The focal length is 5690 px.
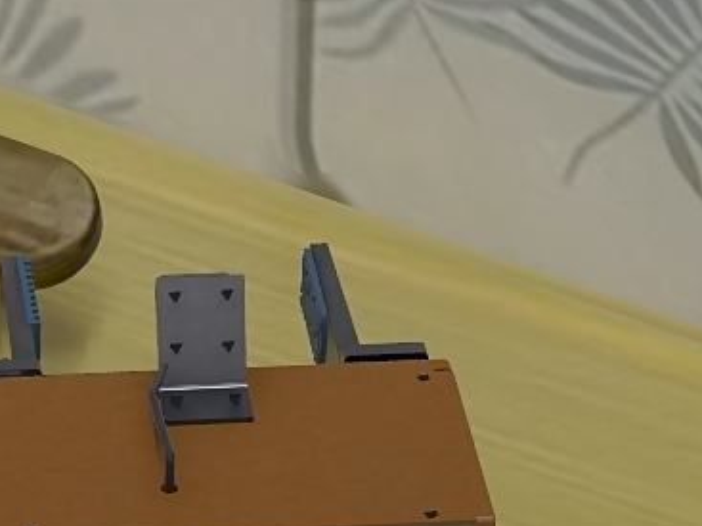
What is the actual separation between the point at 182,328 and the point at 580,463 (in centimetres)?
29.5

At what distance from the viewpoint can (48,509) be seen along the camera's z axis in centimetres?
168.0

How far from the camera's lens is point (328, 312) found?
1796 mm

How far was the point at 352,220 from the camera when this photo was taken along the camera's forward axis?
207.4 cm

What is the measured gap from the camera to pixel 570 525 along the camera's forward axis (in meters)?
1.969

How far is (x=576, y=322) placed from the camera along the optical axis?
2042mm

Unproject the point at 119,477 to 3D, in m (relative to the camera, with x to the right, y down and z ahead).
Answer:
(-0.069, 0.064, 1.696)

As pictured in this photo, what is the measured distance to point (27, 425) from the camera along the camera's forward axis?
171.7 centimetres

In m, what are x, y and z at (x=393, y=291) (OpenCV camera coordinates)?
(0.015, 0.010, 2.048)

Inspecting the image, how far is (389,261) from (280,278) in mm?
41

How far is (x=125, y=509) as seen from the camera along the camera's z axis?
5.518ft

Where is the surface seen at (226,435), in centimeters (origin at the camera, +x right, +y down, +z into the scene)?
(-3.8, 5.2, 171.7)

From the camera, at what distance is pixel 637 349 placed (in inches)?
80.07

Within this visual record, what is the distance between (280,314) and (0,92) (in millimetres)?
154

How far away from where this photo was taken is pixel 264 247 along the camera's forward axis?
206.2cm
